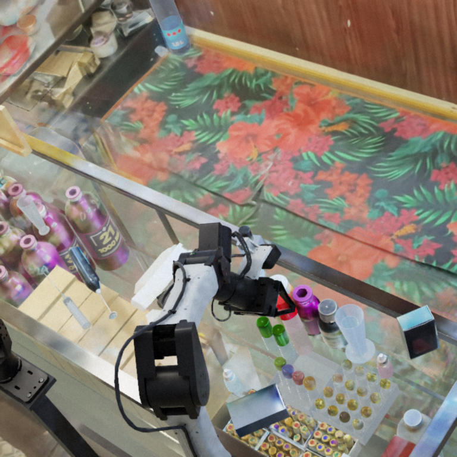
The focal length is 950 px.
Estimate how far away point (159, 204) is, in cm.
217.3
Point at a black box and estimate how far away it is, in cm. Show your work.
Pixel: (418, 319)
Edge pixels: (402, 339), (435, 325)
Size in the image = √((435 - 402)² + (339 - 325)²) = 36 px
Physical size ≈ 6.8 cm
Distance = focal length × physical size / size in the image = 950 × 6.8 / 36 = 179.4 cm
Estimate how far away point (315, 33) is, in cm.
351.9
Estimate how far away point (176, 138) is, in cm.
368.4
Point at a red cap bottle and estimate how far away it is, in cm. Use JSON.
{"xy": [299, 338], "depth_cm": 179.4}
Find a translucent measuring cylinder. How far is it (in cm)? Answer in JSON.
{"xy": [353, 352], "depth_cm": 179.2}
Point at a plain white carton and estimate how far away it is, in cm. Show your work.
Pixel: (156, 274)
Edge pixels: (133, 306), (183, 246)
Size in the image = √((183 - 133)² + (306 - 246)²) = 78 px
Physical size ≈ 17.1 cm
Distance = focal length × physical size / size in the image = 950 × 17.1 / 78 = 208.3 cm
